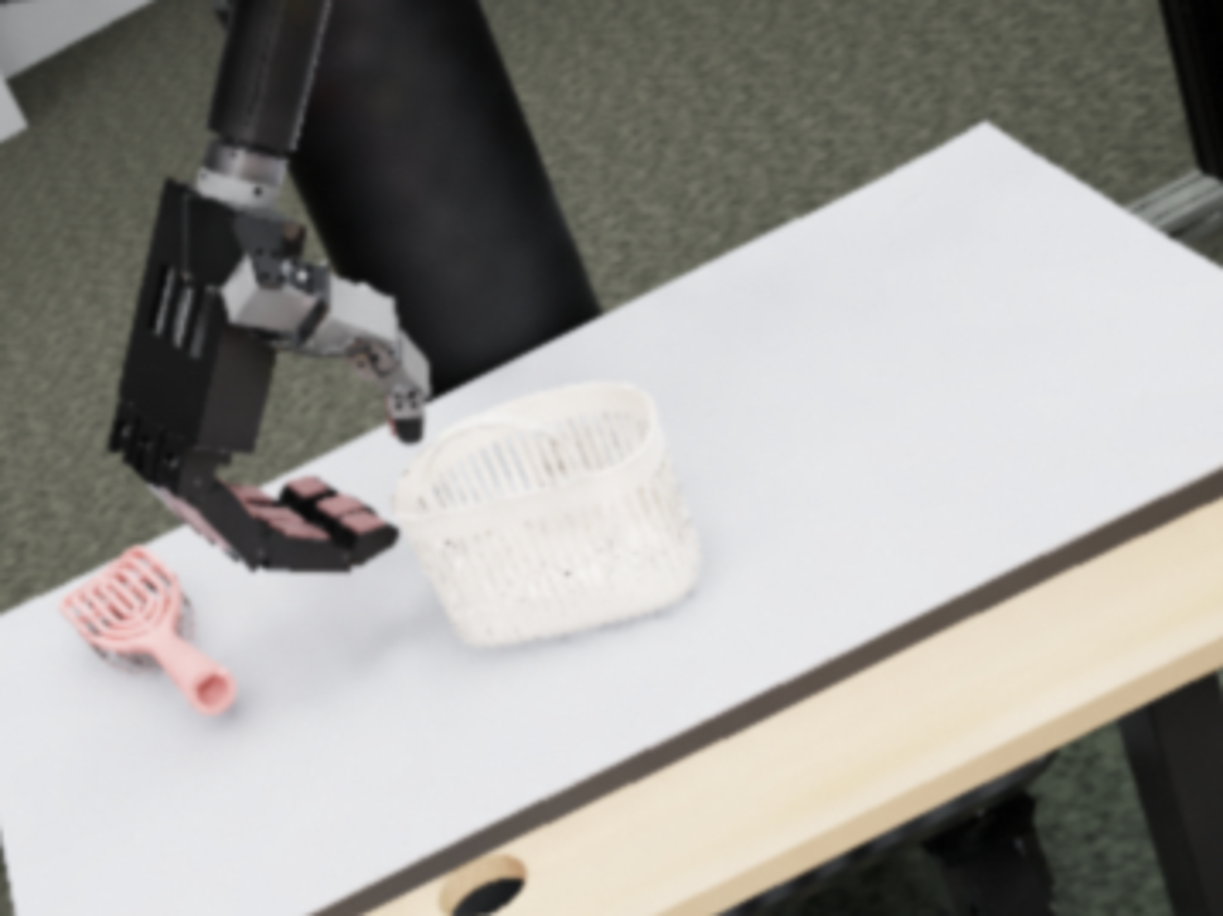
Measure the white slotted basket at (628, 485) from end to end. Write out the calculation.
Actual size ~ 15.2 cm
Endpoints: (419, 560), (673, 475)
Size in pixels = sqrt((673 - 419)**2 + (560 - 475)**2) = 268 px
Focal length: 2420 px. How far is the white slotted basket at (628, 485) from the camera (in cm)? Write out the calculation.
Depth = focal length * actual size / size in pixels = 2420 * 15.2 / 268 = 137.3 cm
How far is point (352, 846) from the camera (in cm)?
132.8
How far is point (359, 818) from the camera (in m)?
1.346
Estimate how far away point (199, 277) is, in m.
1.339
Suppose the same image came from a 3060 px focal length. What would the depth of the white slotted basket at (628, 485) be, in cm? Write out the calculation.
Depth = focal length * actual size / size in pixels = 3060 * 15.2 / 268 = 173.6 cm
